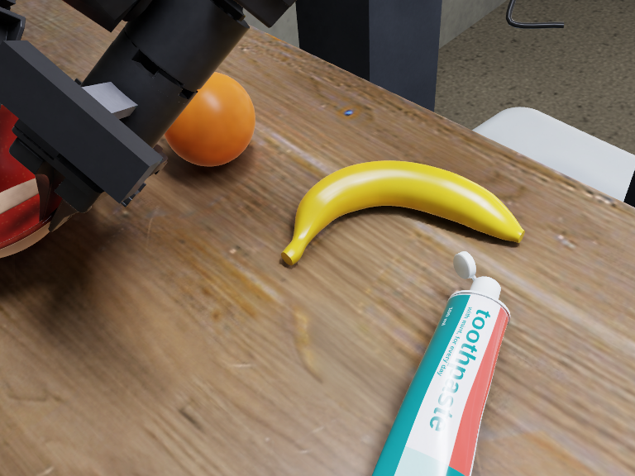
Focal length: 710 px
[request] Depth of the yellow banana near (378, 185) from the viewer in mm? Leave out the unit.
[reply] 525
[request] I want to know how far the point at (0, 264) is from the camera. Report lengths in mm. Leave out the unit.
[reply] 534
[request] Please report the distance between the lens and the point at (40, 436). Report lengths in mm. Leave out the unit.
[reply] 432
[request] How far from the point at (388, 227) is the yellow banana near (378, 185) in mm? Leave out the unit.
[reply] 33
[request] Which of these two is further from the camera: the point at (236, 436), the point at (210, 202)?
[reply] point at (210, 202)
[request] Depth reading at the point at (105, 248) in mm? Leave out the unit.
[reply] 538
